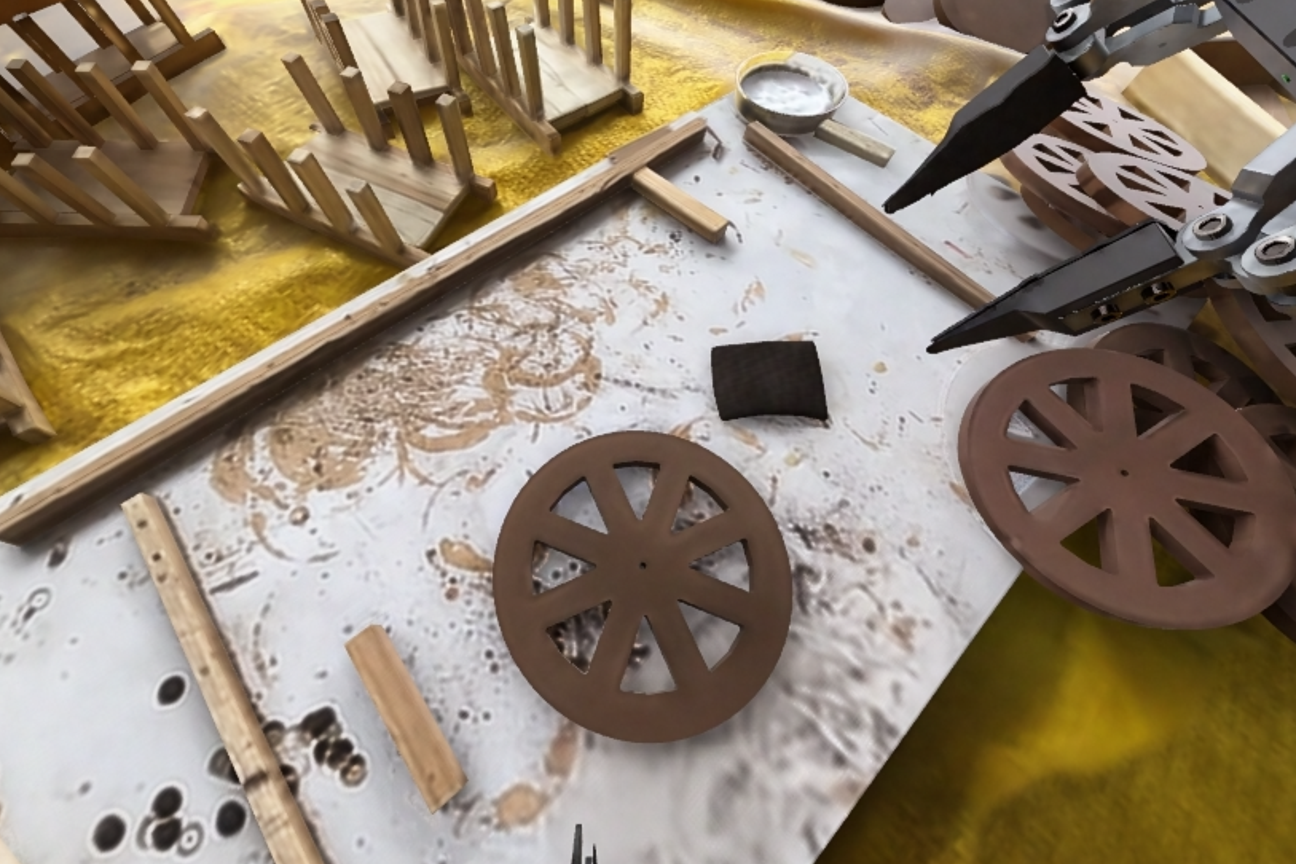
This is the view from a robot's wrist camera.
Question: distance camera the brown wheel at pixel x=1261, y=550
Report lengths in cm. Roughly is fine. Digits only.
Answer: 20

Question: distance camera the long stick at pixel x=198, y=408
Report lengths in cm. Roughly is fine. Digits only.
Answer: 23

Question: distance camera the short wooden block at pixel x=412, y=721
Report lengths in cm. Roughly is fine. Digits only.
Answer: 18

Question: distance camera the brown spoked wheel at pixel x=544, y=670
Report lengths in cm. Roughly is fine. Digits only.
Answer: 19

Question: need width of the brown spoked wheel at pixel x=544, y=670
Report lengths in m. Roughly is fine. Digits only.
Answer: 0.13

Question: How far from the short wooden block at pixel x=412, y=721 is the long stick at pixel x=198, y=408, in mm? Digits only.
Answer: 178

